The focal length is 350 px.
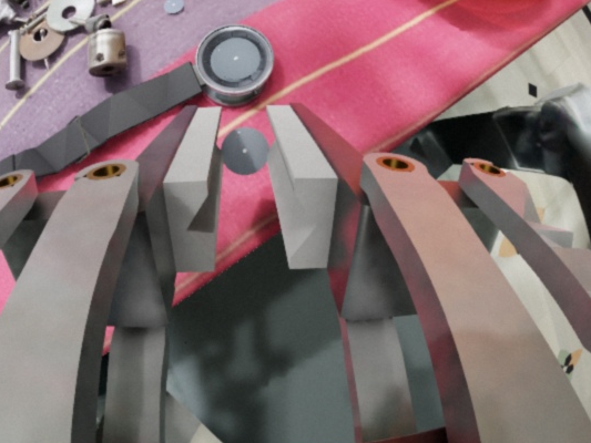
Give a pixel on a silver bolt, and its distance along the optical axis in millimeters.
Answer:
(14, 83), 134 millimeters

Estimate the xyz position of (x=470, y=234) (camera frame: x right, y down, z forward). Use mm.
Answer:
(19, 1, 35)

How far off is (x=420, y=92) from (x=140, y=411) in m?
0.178

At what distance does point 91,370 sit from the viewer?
2.0 centimetres

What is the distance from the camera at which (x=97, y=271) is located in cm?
2.6

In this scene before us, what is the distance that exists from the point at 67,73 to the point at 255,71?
0.327 feet

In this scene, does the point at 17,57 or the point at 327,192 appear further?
the point at 17,57

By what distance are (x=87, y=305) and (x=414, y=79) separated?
0.180m

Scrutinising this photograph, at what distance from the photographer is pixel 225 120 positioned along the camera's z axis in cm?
15.6

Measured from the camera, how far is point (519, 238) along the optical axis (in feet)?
0.130

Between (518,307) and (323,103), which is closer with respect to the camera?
(518,307)

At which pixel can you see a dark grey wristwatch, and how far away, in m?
[115,114], 0.141 m

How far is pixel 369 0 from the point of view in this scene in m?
0.160

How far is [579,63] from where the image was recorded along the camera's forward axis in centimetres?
88.9

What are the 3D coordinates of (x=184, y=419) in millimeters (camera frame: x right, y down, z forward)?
(-278, 520, 790)

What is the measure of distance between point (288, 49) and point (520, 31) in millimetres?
152

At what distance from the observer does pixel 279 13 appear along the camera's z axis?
15.5 cm

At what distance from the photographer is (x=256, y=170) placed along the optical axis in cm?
11.7

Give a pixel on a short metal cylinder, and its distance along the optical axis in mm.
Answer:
(114,53), 133 mm
